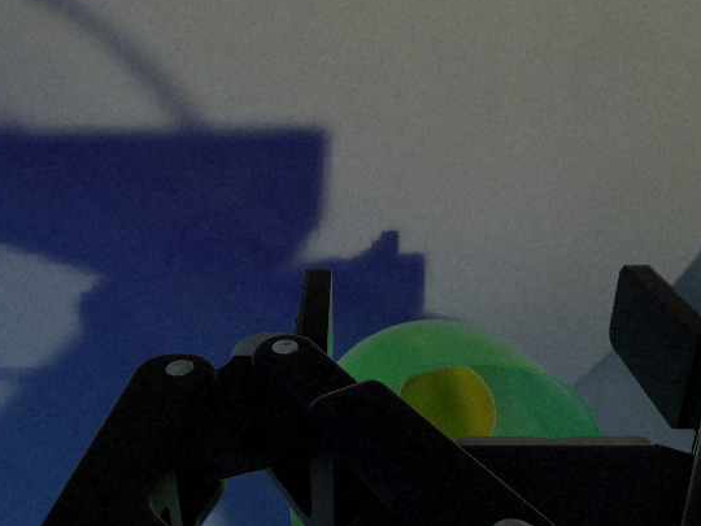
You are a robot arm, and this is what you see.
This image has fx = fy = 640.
Input: Let me know the depth of the surface at (245, 21). Report lengths in m.
Output: 0.276 m.
Input: Using depth, how far is the surface at (645, 460) from the surface at (277, 157), in m?
Output: 0.239 m.
Input: Could you check if the surface at (277, 157) is closer to the camera than 0.2 m? Answer yes or no.
Output: No.
Input: How far is the surface at (181, 177) from where the picture was taken, in m?
Output: 0.302 m.
Input: Quick one: the surface at (658, 191) or the surface at (52, 508), which is farther out from the camera?
Output: The surface at (658, 191).
Input: For my depth test, please say which of the surface at (243, 357) and the surface at (645, 460) is the farther object.
Output: The surface at (243, 357).
Input: How far do you reckon the surface at (52, 508) is from the surface at (181, 177), in m?
Output: 0.236 m.
